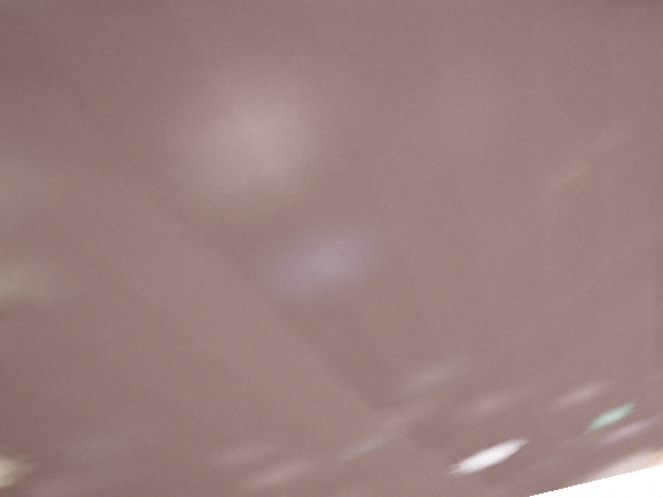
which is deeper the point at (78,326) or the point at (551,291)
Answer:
the point at (551,291)
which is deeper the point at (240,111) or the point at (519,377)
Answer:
the point at (519,377)
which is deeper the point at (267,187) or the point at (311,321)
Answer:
the point at (311,321)
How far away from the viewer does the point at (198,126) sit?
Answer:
approximately 44.9 cm
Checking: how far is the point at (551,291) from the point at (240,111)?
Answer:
approximately 50.7 cm
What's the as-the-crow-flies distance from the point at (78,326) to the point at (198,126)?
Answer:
approximately 24.2 cm
